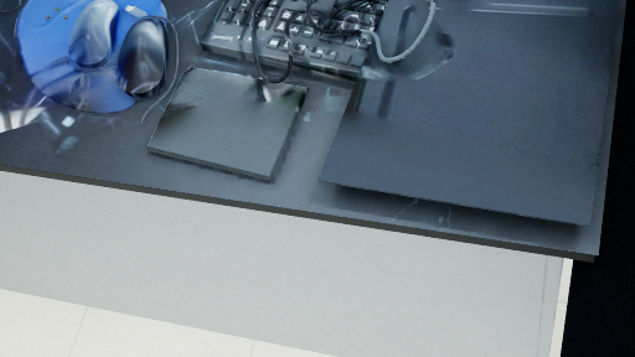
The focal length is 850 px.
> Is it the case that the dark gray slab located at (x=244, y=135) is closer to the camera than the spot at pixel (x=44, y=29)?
Yes
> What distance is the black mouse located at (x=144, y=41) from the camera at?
1174 mm
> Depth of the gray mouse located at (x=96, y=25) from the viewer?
1208 mm
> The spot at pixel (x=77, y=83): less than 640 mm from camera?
No
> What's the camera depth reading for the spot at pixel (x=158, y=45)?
1181 mm
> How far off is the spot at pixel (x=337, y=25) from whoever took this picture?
1136 mm
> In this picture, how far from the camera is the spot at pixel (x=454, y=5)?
1111 mm
